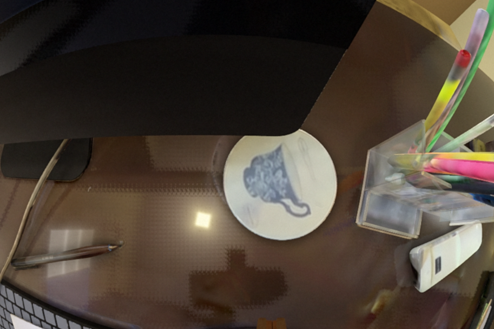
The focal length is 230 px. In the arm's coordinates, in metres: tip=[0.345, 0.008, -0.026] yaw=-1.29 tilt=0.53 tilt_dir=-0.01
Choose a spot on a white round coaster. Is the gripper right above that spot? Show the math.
White round coaster: pixel (275, 169)
Where the gripper would land: (256, 289)
Error right in the image ≈ 0.015 m
Error up in the image ≈ 0.102 m
Image right, in the arm's axes = (cos(yaw), sin(yaw)) = (cos(-1.29), sin(-1.29)) = (0.277, -0.961)
Image up, in the arm's axes = (-sin(yaw), cos(yaw)) = (0.961, 0.277)
Move = error right · image right + error up · image up = 0.015 · (0.277, -0.961) + 0.102 · (0.961, 0.277) = (0.102, 0.014) m
New position = tip + move = (0.345, 0.008) + (0.102, 0.014) = (0.447, 0.022) m
Distance to move = √(0.102² + 0.014²) = 0.103 m
Lined up (within 0.02 m)? 0.103 ≥ 0.02, so no
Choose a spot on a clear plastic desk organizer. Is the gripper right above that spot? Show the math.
Clear plastic desk organizer: pixel (401, 191)
Where the gripper would land: (256, 289)
Error right in the image ≈ 0.123 m
Error up in the image ≈ 0.079 m
Image right, in the arm's axes = (cos(yaw), sin(yaw)) = (cos(-1.29), sin(-1.29)) = (0.277, -0.961)
Image up, in the arm's axes = (-sin(yaw), cos(yaw)) = (0.961, 0.277)
Move = error right · image right + error up · image up = 0.123 · (0.277, -0.961) + 0.079 · (0.961, 0.277) = (0.110, -0.096) m
New position = tip + move = (0.345, 0.008) + (0.110, -0.096) = (0.455, -0.088) m
Distance to move = √(0.110² + (-0.096)²) = 0.146 m
Lined up (within 0.02 m)? 0.146 ≥ 0.02, so no
